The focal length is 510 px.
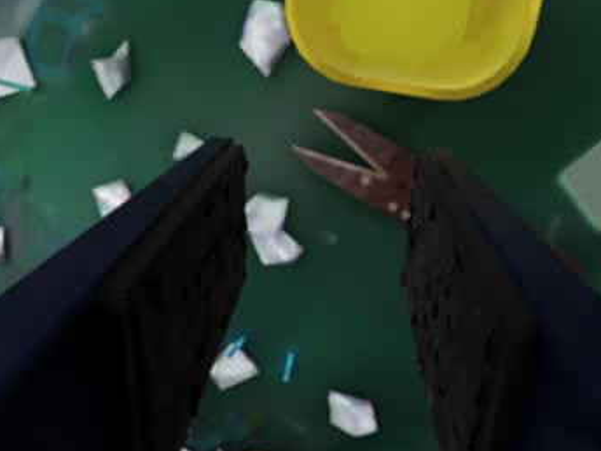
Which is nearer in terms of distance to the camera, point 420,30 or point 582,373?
point 582,373

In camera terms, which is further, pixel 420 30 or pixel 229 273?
pixel 420 30

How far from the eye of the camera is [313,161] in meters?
0.17

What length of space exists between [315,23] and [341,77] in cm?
3.0

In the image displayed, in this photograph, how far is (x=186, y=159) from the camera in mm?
72

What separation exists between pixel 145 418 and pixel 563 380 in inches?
1.30

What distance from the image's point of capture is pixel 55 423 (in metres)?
0.04

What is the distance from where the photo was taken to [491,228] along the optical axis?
51 mm

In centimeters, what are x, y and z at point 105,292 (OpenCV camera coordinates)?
(-1.5, 0.5, 4.0)

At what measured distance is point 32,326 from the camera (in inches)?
1.35

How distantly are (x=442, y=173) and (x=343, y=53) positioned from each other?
0.318ft

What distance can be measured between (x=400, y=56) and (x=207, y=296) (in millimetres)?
121

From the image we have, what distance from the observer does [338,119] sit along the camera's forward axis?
16.4 cm

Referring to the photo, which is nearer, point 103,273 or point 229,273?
point 103,273

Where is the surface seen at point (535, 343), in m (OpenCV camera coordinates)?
(0.017, 0.009, 0.037)

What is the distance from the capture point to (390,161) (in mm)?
165

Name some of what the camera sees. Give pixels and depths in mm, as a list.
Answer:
- reddish-brown thread snips (390, 177): 167 mm
- white scrap (353, 409): 191 mm

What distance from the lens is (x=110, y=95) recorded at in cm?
17.2
